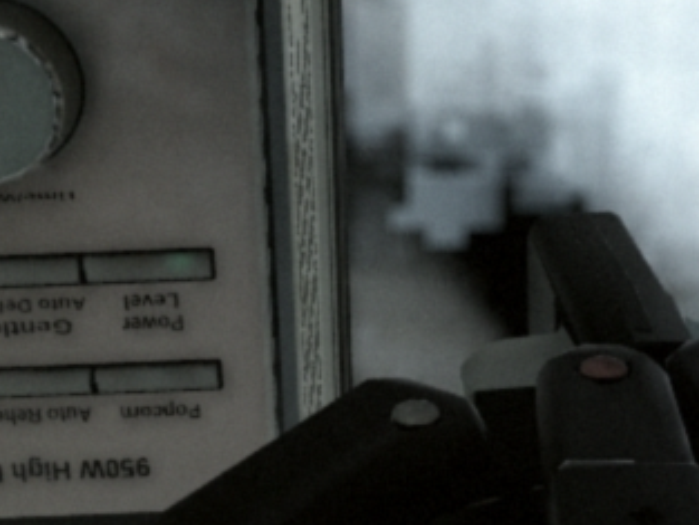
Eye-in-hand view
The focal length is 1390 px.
Pixel 193,313 — depth?
A. 24.4 cm
B. 6.4 cm
C. 3.3 cm
D. 12.5 cm
Answer: A
need distance pixel 680,264 to pixel 512,121
A. 3.1 cm
B. 4.7 cm
Answer: A
Depth to pixel 313,193, please.
A. 34.4 cm
B. 17.6 cm
C. 67.1 cm
Answer: B
What is the Euclidean distance between pixel 193,313 and pixel 635,208?
A. 20.8 cm
B. 96.9 cm
C. 44.9 cm
D. 9.6 cm
Answer: D
